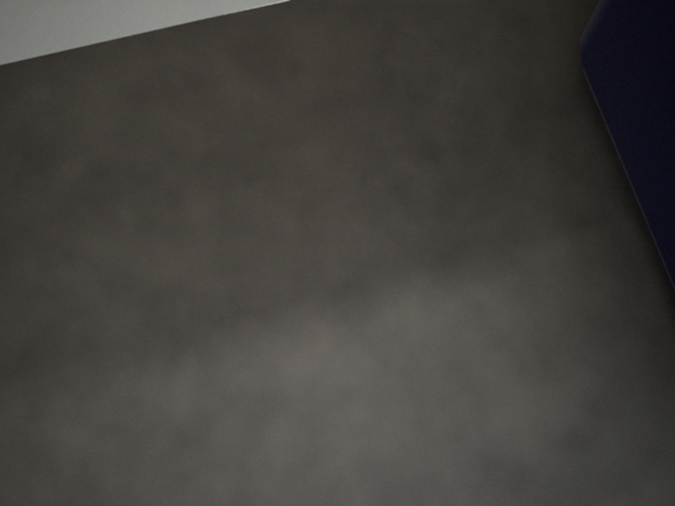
What is the depth value of the point at (374, 292)? -> 0.998 m.
Between the point at (360, 329) and the point at (192, 186), how far is it? -> 0.226 m.
Let me know the depth of the point at (604, 367). -> 0.986 m.
I want to know how far the point at (192, 186) is from the camera. -> 1.025 m.
What distance separates the point at (242, 355) from the camera? -> 0.968 m.
How far is the point at (242, 355) from the point at (323, 43)? -> 0.356 m.
How far away from the viewer does the point at (545, 236) sit? -> 1.029 m.
